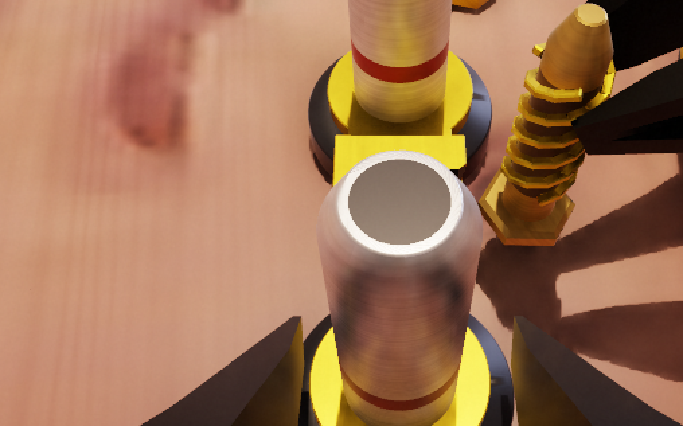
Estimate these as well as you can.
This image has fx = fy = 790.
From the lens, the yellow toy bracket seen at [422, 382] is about 12cm away.
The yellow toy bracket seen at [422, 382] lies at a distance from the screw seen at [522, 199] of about 5cm.
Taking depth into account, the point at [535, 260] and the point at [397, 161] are 9cm apart.
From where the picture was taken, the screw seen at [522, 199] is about 15cm away.
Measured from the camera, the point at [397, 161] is 10cm away.
